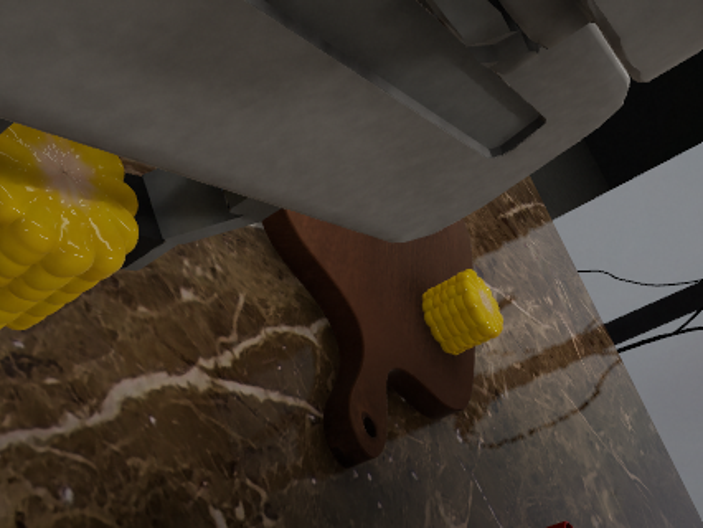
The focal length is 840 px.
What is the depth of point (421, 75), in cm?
15.5
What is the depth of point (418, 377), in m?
0.48
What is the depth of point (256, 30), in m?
0.12
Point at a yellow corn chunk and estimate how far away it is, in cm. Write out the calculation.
Pixel: (476, 314)
Edge pixels: (445, 280), (477, 344)
Size in the image = √((477 - 445)² + (344 - 280)²) = 72 px
Real size ≈ 4.4 cm
Depth = focal length · real size / size in the image = 840 · 4.4 / 72 = 51.3 cm
